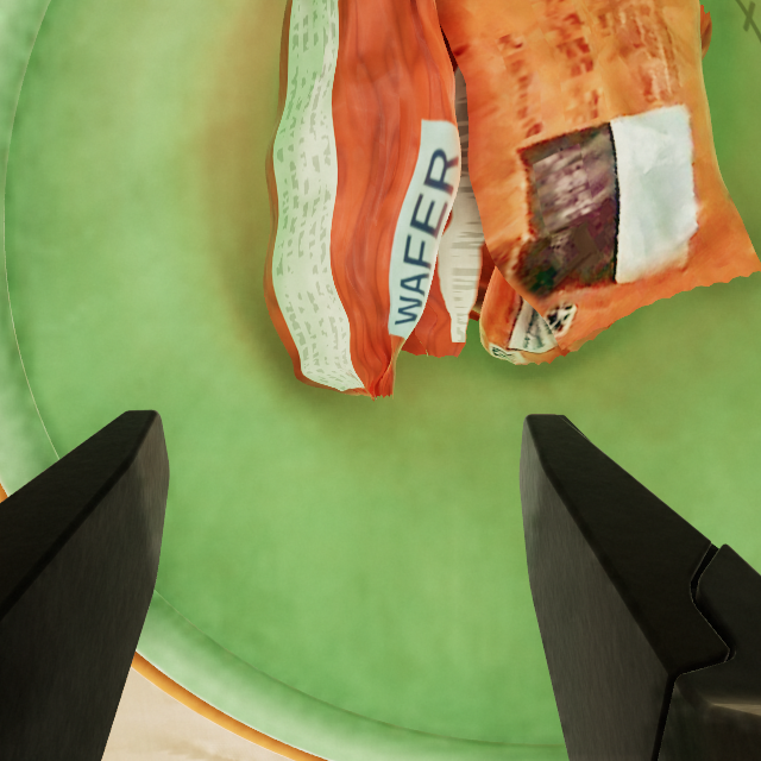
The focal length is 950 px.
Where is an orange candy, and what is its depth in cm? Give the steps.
Pixel: (621, 94)
Endpoints: (471, 182), (710, 123)
Apparent size = √((710 − 471)² + (182 − 123)²) = 246 px
Actual size ≈ 4.7 cm
Depth = focal length × actual size ÷ apparent size = 950 × 4.7 ÷ 246 = 18.2 cm
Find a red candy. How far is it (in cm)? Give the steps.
Pixel: (351, 121)
Endpoints: (268, 197), (453, 201)
Apparent size = √((453 − 268)² + (201 − 197)²) = 185 px
Actual size ≈ 3.6 cm
Depth = focal length × actual size ÷ apparent size = 950 × 3.6 ÷ 185 = 18.5 cm
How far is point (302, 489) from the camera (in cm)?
18.3
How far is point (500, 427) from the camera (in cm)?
22.3
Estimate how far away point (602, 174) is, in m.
0.176
